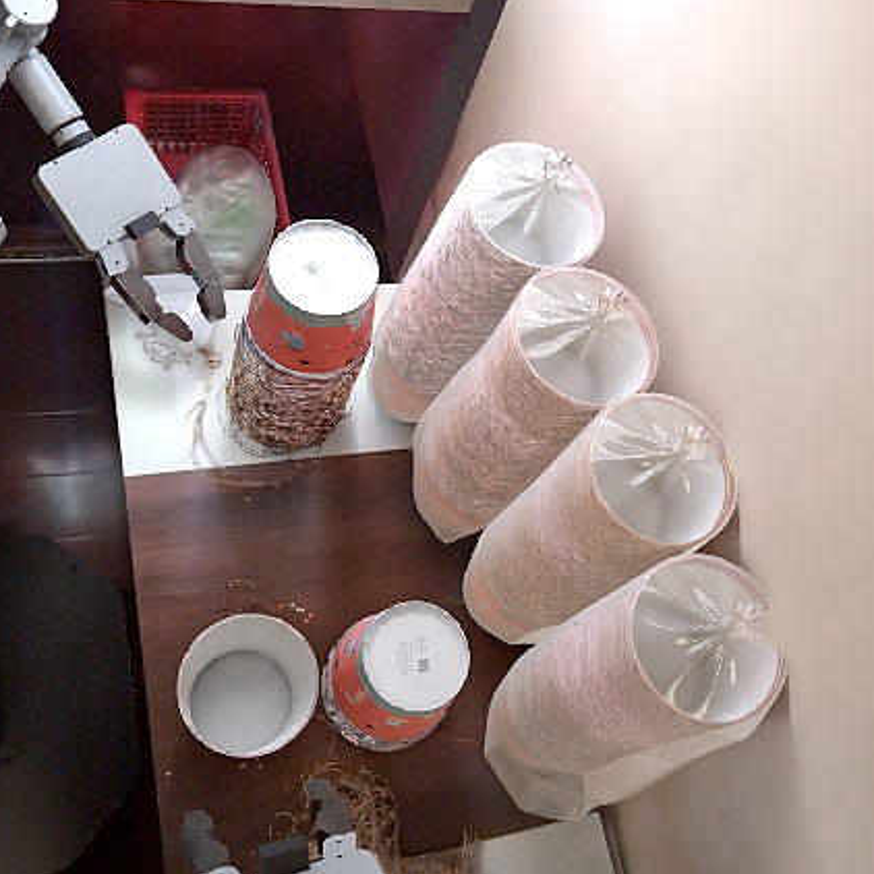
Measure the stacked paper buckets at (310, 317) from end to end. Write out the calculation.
Physical size ≈ 19.5 cm
Endpoints: (287, 370), (352, 228)
Size in pixels = √((352 - 287)² + (370 - 228)²) = 156 px
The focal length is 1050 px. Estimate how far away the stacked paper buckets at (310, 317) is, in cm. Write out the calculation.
Depth = focal length × physical size / size in pixels = 1050 × 19.5 / 156 = 131.2 cm
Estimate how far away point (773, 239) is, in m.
1.017
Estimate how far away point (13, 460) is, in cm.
201.8
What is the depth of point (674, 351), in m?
1.212
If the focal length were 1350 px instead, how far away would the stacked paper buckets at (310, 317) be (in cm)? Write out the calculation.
Depth = focal length × physical size / size in pixels = 1350 × 19.5 / 156 = 168.8 cm
